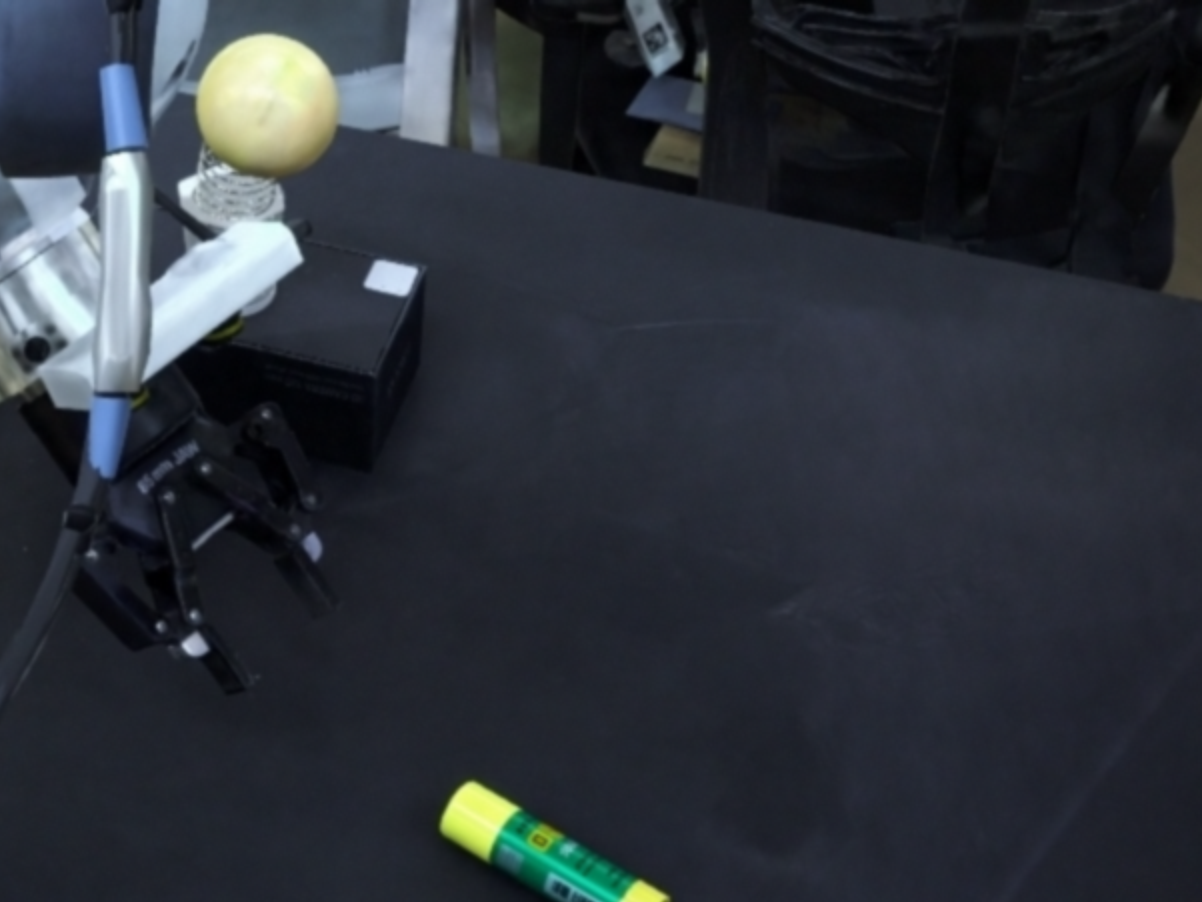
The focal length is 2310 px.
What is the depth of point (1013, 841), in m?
1.154
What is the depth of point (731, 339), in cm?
140.7
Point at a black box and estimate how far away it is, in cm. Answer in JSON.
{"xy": [307, 311], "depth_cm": 129.7}
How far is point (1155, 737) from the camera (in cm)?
120.3
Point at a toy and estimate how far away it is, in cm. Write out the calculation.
Pixel: (263, 119)
Endpoints: (200, 125), (323, 151)
Apparent size = sqrt((323 - 200)**2 + (151 - 125)**2) = 126 px
Physical size ~ 6.4 cm
Distance from the camera = focal length * physical size / apparent size = 2310 * 6.4 / 126 = 117.3 cm
